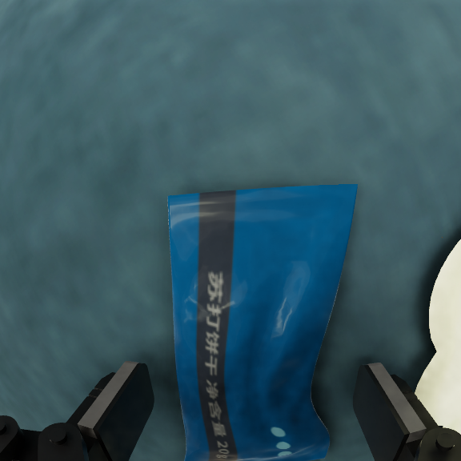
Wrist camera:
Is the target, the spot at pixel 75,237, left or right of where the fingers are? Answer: Left.
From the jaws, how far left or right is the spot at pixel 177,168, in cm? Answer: Left 2.4 centimetres.
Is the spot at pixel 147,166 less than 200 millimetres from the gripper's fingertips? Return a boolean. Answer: True
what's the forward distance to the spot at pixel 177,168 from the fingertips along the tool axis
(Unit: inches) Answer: Around 0.2 inches.
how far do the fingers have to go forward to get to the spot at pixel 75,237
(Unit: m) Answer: Around 0.006 metres.
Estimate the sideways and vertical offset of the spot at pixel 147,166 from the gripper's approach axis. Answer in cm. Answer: Left 3.4 centimetres, then up 7.6 centimetres.
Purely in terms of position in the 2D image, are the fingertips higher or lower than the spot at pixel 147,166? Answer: Lower.
